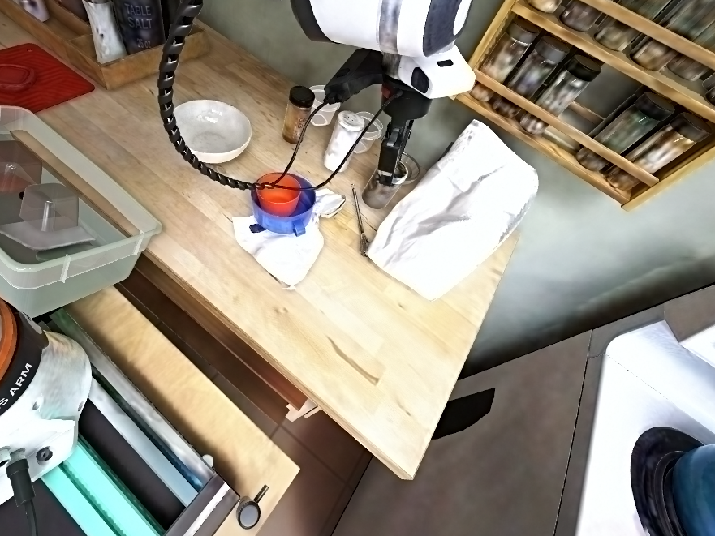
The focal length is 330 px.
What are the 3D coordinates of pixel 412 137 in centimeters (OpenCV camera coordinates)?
(11.1, -29.3, 74.0)

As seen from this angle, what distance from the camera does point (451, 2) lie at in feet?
0.97

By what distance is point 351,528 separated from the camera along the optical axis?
1029mm

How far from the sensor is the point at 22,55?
1.760ft

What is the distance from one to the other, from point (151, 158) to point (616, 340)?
34.61 inches

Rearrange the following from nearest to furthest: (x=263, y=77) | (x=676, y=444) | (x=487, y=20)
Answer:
(x=487, y=20)
(x=676, y=444)
(x=263, y=77)

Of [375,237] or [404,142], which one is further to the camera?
[375,237]

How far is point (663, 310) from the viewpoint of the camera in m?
0.61

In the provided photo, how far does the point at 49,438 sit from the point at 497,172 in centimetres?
66.8

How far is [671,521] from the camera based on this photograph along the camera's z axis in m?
0.53

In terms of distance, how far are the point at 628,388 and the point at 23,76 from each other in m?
1.19

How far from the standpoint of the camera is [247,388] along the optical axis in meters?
1.11

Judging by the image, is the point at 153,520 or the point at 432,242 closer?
the point at 153,520

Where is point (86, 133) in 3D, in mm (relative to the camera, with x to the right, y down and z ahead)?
(-479, -238, 509)

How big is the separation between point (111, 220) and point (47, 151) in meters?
0.18

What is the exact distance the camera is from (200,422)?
0.42 meters

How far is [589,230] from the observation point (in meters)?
0.70

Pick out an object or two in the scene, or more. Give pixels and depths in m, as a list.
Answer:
- spice jar (523, 78): 0.498 m
- white bag (446, 239): 0.514 m
